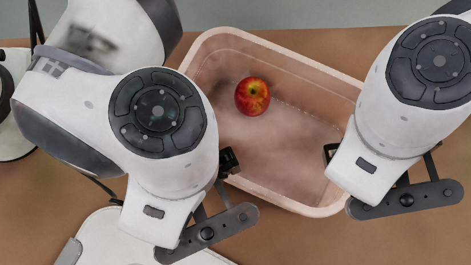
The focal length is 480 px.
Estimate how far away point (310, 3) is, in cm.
180.6
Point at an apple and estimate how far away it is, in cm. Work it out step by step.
Pixel: (254, 89)
Endpoints: (252, 76), (252, 117)
Size in pixels = 117 − 76 = 41 px
True size ≈ 7.3 cm
Depth = focal length × true size / size in pixels = 480 × 7.3 / 41 = 85.5 cm
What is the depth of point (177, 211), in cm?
47.1
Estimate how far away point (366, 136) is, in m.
0.45
